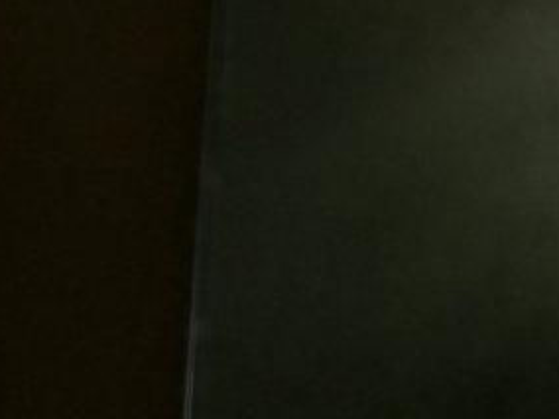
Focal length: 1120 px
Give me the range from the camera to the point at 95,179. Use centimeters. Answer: Depth: 11.7 cm.
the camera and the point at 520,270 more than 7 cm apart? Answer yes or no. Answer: yes
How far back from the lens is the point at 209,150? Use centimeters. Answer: I'd estimate 10.7 cm.
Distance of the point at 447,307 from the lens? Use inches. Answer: Its depth is about 5.3 in.
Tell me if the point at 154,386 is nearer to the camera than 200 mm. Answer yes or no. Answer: yes
